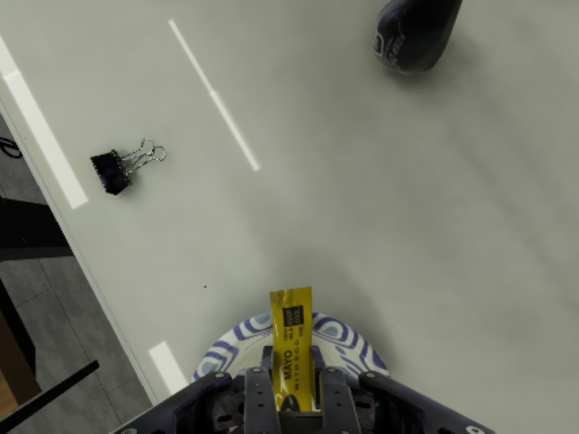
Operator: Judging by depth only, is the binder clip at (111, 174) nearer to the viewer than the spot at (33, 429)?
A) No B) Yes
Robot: B
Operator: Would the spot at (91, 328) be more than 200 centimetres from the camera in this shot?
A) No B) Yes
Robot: A
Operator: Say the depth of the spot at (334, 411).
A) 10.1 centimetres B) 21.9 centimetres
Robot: A
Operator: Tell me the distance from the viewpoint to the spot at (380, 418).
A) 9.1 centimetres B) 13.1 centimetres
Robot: B
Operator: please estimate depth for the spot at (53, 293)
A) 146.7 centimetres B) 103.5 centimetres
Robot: B
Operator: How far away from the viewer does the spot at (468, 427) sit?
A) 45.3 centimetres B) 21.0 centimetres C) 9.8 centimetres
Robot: C
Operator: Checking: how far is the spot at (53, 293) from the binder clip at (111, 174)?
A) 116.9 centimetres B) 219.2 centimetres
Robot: A
